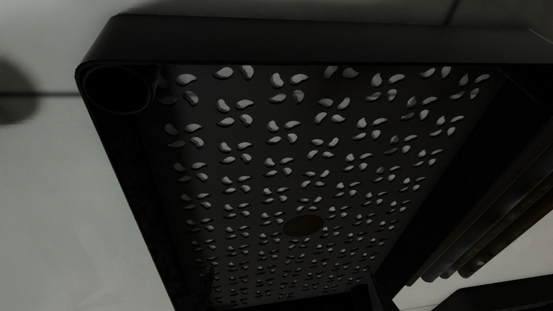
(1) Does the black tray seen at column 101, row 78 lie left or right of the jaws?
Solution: left
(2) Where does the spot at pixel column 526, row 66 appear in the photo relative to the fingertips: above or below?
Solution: above
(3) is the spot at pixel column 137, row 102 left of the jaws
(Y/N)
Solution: Y
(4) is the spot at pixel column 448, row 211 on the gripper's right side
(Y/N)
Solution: Y
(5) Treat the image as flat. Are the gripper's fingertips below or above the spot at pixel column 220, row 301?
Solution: above
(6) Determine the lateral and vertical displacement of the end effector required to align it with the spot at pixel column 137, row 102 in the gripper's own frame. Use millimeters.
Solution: left by 58 / up by 66
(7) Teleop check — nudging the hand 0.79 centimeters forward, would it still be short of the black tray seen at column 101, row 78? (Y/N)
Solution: Y
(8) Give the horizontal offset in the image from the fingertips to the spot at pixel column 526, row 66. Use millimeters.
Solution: right by 101
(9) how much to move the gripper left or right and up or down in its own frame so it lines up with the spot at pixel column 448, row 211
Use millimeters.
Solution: right by 121 / down by 49
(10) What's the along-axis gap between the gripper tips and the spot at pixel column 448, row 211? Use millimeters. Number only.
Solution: 104
